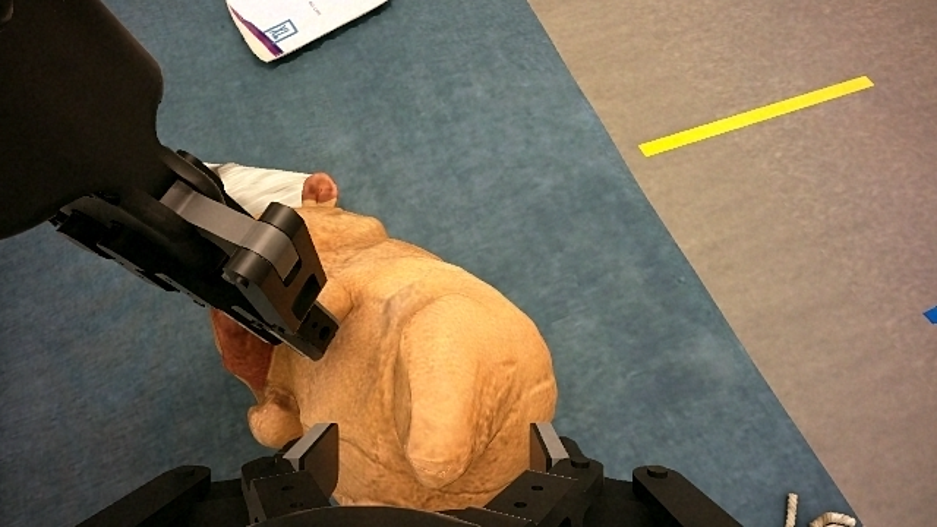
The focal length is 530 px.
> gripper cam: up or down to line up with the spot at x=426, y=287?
up
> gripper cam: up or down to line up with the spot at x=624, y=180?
up
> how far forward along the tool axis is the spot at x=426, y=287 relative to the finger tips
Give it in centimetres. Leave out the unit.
7.9
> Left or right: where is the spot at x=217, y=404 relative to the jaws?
left
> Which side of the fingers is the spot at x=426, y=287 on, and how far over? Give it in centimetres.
left by 0.9
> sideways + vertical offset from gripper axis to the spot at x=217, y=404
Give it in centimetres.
left by 19.8 / down by 5.2
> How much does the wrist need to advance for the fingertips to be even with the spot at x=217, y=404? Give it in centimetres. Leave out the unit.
26.1
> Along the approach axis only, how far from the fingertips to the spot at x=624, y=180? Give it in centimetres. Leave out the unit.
37.1
